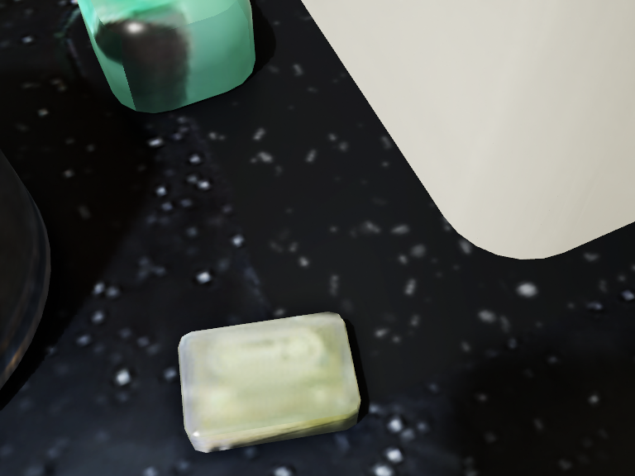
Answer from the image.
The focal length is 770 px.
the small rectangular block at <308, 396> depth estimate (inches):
5.8
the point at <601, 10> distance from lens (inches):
3.3
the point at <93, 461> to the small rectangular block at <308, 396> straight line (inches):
1.7
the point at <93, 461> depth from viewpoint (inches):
5.9
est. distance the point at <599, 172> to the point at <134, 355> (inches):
3.9
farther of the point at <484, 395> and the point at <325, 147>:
point at <325, 147>
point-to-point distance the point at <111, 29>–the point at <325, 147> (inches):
2.3
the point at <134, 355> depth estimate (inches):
6.3
